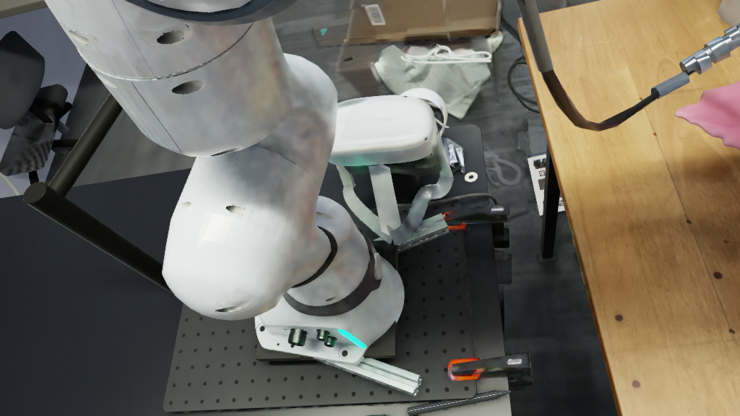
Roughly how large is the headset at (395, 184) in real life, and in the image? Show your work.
Actual size ≈ 19.7 cm
Edge pixels: (368, 96), (411, 235)
Size in the image = √((411 − 368)² + (235 − 96)²) = 145 px
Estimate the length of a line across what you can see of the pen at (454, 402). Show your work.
Actual size ≈ 13.9 cm
Edge pixels: (407, 412), (510, 391)
Size in the image = √((510 − 407)² + (412 − 391)²) = 105 px
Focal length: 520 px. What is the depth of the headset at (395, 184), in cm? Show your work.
Distance from the camera = focal length × actual size ÷ size in the image = 520 × 19.7 ÷ 145 = 70.6 cm
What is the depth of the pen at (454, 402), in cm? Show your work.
Distance from the camera = focal length × actual size ÷ size in the image = 520 × 13.9 ÷ 105 = 68.8 cm
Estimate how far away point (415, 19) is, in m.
2.23
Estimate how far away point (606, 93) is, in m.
0.82
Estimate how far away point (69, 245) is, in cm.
101.8
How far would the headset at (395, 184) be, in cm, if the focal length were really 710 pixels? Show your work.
Distance from the camera = focal length × actual size ÷ size in the image = 710 × 19.7 ÷ 145 = 96.5 cm
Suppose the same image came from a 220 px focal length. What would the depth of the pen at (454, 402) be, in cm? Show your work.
Distance from the camera = focal length × actual size ÷ size in the image = 220 × 13.9 ÷ 105 = 29.1 cm
